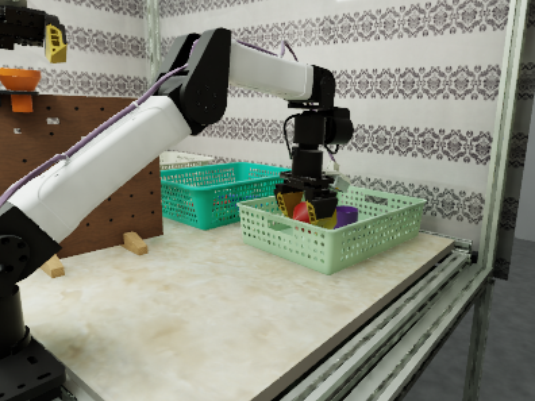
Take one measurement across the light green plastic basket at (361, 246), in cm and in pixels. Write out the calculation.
Physical size ≈ 37.9 cm
Edge pixels: (243, 242), (421, 221)
Size in the image = √((421 − 243)² + (242 − 221)²) = 179 px
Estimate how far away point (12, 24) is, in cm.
62.8
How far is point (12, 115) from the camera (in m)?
0.586
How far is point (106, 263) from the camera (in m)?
0.680
